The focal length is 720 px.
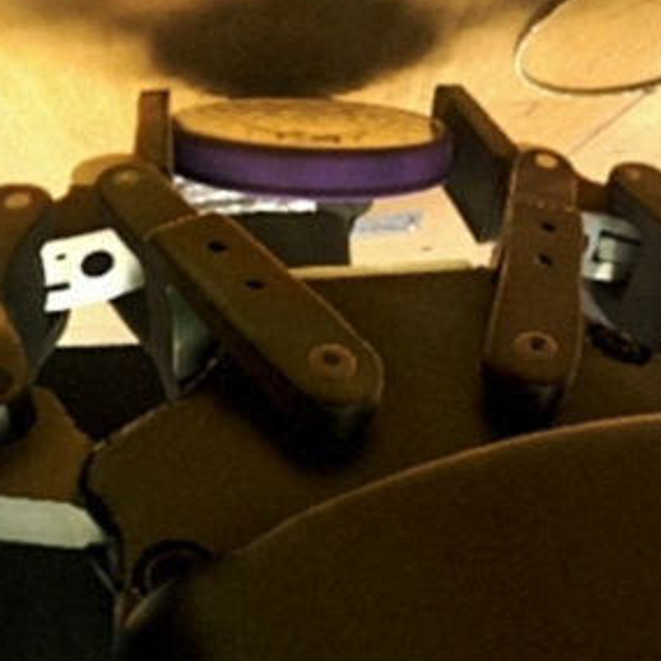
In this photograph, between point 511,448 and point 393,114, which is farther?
point 393,114

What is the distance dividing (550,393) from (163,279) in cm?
5.5

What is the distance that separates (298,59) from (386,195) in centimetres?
5.3

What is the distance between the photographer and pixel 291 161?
12.9 centimetres

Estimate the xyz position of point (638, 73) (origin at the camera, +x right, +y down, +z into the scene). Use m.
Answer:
(0.097, -0.072, 0.196)

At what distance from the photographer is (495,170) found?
14.0cm

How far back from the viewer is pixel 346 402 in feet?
0.261

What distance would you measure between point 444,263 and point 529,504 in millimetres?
67

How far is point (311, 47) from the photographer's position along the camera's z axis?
0.160 m

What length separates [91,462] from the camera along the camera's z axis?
7.7cm

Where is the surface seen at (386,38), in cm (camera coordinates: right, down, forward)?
(1.5, -6.8, 15.9)

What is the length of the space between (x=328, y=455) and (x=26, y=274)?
0.178ft

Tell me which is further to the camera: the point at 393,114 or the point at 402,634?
the point at 393,114

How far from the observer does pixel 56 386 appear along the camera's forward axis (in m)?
0.933

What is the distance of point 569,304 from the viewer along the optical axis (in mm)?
94

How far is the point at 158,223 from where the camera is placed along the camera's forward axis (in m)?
0.106
